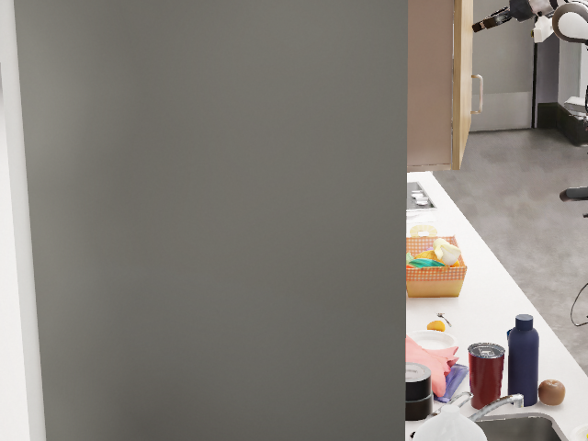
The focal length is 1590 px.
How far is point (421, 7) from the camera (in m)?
3.846
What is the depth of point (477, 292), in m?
4.554
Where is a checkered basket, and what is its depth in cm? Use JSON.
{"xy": [418, 278], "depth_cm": 448.4}
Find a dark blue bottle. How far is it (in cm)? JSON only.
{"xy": [522, 356], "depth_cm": 379.2}
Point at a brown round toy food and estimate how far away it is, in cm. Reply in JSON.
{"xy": [553, 389], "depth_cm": 381.1}
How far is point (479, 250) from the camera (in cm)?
488.8
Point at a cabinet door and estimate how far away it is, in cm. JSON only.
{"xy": [466, 75], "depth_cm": 412.2}
